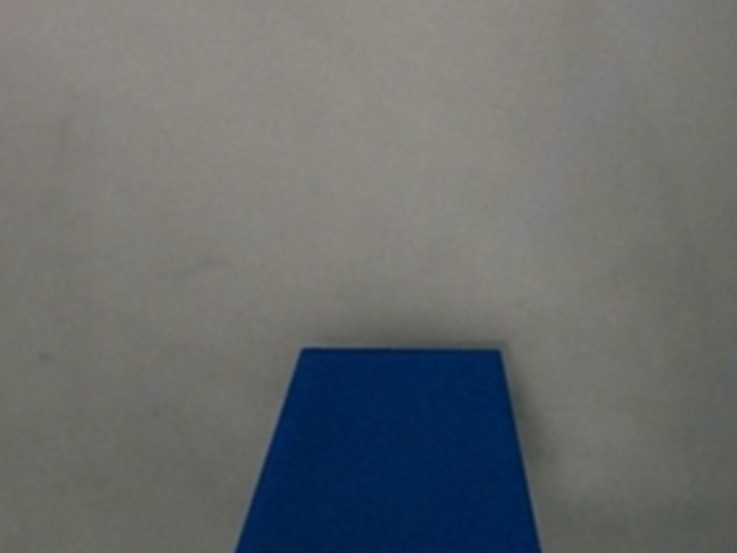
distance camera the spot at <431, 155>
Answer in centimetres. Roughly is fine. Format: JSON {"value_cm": 14}
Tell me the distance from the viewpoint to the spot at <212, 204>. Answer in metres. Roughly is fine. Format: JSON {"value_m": 0.15}
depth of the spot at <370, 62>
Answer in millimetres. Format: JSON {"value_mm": 133}
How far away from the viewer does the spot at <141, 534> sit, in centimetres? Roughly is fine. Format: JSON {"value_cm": 20}
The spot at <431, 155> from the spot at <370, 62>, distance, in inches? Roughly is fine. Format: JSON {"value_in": 1}
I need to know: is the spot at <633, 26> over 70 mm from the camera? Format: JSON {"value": true}
